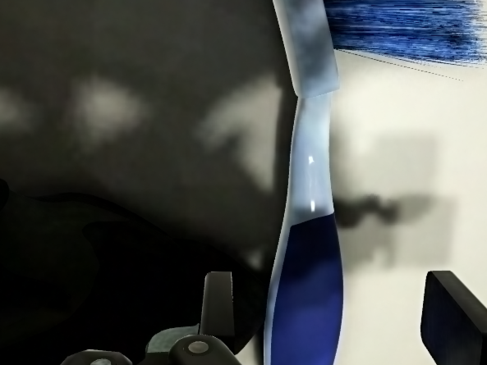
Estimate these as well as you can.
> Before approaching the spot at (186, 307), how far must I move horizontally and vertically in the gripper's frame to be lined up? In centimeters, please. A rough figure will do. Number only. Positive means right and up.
[-4, -3]
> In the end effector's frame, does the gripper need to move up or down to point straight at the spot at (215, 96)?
up
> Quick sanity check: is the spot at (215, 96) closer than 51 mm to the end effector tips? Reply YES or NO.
NO.
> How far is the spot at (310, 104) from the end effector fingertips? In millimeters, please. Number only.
63
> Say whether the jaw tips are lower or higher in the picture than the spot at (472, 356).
Higher.
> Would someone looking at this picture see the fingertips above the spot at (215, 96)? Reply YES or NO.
NO.
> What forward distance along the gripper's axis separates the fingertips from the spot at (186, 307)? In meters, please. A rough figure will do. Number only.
0.05
